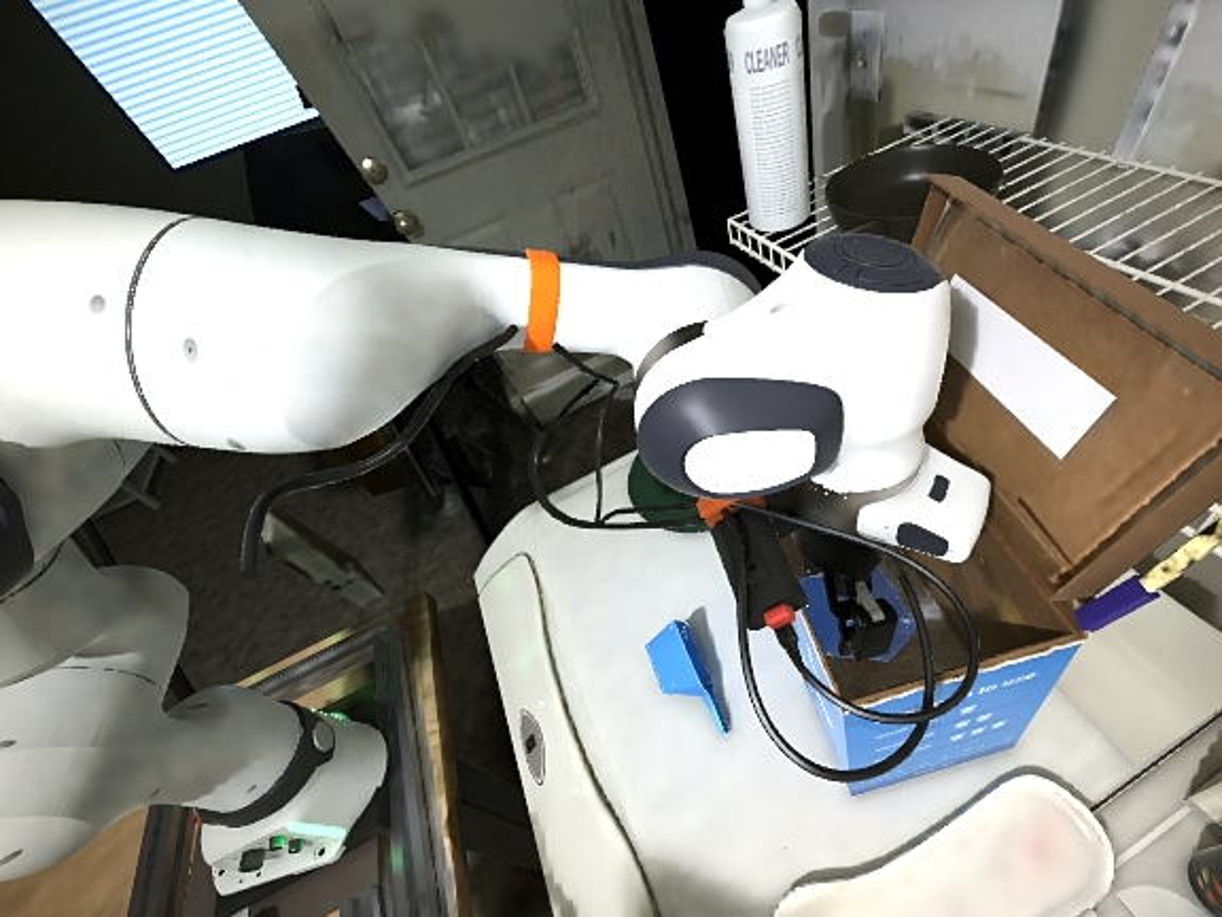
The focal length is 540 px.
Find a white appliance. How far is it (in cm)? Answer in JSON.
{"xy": [597, 858], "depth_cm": 56.0}
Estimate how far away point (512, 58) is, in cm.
158.5
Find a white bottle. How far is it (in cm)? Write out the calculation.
Pixel: (769, 170)
Opposite edges: (736, 116), (805, 113)
Size in the image = √((805 - 736)² + (116 - 113)²) = 69 px
Real size ≈ 7.4 cm
Distance = focal length × real size / size in the image = 540 × 7.4 / 69 = 57.9 cm
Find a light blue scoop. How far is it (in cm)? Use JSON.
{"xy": [669, 661], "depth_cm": 59.2}
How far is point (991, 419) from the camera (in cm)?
39.1
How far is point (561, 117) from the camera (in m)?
1.722
